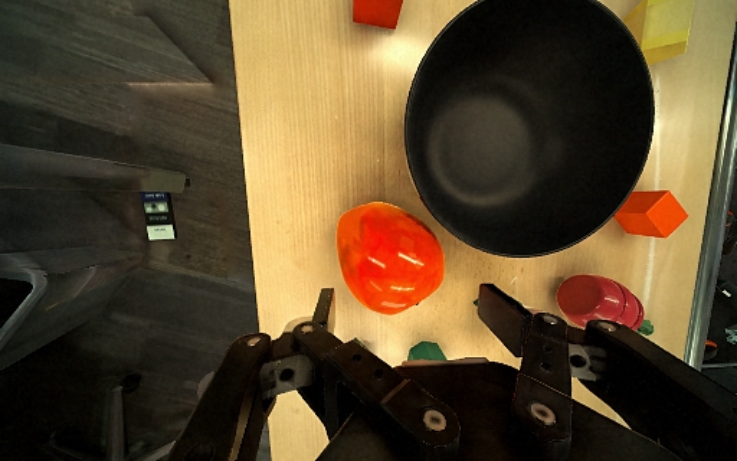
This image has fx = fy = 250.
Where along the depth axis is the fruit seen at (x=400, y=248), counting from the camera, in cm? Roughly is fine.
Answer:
16 centimeters
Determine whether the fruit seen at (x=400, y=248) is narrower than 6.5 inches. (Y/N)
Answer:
Y
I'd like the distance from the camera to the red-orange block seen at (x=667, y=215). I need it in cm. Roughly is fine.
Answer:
21 centimeters
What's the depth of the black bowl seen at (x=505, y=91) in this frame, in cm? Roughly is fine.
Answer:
22 centimeters
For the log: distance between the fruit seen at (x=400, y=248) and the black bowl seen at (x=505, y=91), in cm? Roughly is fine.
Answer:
17 centimeters
